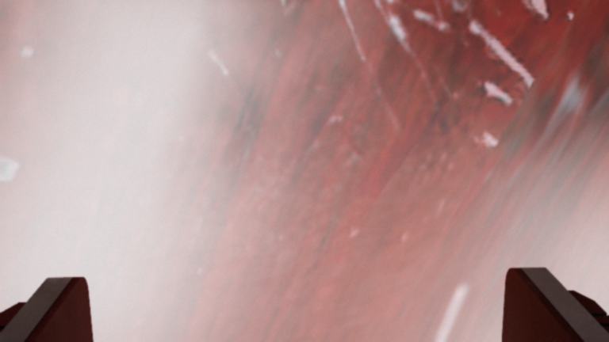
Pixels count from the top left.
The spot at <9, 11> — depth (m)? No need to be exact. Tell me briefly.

Maybe 0.21m.

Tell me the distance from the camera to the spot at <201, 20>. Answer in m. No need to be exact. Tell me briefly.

It's about 0.21m away.

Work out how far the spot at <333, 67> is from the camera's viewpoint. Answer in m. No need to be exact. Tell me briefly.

0.21m, roughly.

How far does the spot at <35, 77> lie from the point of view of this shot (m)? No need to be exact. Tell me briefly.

It's about 0.21m away.

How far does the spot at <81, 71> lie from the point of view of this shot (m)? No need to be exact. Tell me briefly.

0.21m, roughly.

